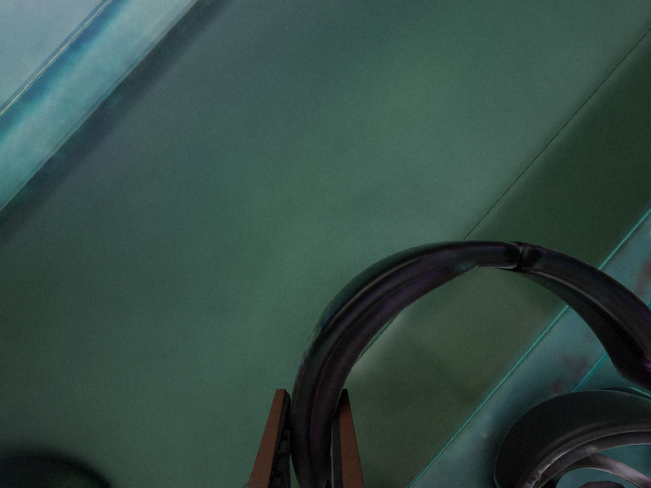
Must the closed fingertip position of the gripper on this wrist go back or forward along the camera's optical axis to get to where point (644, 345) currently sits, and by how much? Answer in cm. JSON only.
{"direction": "back", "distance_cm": 1.7}

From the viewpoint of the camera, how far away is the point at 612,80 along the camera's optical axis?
0.18m

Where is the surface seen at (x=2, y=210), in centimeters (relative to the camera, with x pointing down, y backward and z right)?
(-2.4, -15.6, -23.2)

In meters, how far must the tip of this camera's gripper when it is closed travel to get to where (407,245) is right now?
0.13

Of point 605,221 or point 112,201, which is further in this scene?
point 605,221

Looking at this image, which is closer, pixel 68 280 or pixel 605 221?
pixel 68 280

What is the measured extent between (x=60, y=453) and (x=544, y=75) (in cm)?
49.6

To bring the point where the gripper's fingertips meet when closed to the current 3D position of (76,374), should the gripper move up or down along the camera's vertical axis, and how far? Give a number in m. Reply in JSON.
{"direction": "down", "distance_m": 0.023}

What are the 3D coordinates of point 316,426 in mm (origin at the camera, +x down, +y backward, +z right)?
(72, -85, -3)

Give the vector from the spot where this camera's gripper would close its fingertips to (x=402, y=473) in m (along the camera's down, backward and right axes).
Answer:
(0.115, -0.081, 0.071)

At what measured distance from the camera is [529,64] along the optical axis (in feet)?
0.60

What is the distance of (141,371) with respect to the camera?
0.562 feet

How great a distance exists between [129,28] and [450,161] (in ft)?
0.85

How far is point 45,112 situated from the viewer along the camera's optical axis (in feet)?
0.51

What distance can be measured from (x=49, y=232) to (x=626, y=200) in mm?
471

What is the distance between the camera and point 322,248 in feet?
0.58

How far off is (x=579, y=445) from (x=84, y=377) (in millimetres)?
362

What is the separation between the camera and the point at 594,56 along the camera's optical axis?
0.18 meters

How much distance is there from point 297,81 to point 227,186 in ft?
0.33

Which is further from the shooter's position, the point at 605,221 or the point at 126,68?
the point at 605,221

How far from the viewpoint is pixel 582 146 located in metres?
0.18

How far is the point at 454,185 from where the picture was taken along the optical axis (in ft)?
0.60

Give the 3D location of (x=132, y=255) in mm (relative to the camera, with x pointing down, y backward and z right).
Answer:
(9, -169, -150)

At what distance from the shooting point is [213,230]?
0.563 ft

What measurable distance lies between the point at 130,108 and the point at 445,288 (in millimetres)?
286
